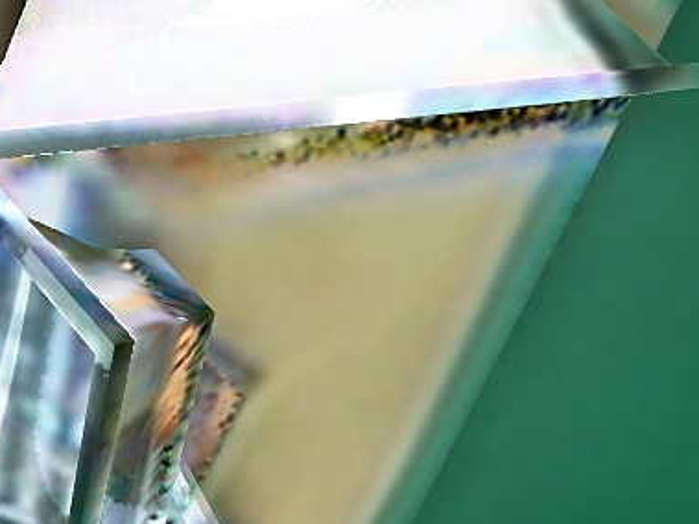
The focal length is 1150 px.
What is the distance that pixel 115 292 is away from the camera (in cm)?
11.9

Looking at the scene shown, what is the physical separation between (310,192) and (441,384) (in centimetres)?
3.6

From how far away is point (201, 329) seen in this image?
0.125 meters

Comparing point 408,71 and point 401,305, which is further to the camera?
point 401,305

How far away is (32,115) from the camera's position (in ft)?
0.296

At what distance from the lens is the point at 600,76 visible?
0.305 feet

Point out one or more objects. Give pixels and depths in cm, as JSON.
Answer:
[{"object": "reflector", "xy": [13, 491], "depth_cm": 14.5}]

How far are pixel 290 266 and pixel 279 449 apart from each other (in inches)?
1.19

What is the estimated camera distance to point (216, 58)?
0.094 metres

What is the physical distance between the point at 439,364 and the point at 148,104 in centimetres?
6.9

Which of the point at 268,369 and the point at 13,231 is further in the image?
the point at 268,369

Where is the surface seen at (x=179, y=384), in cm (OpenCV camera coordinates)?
(-1.9, 1.4, 12.8)

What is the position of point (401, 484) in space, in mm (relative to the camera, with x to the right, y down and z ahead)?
(7, 32, 162)

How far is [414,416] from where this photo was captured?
154 millimetres

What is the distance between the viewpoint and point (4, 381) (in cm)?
13.4

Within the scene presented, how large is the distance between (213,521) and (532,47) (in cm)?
7.9

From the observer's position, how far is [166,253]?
0.132m

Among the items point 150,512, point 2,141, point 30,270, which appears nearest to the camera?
point 2,141
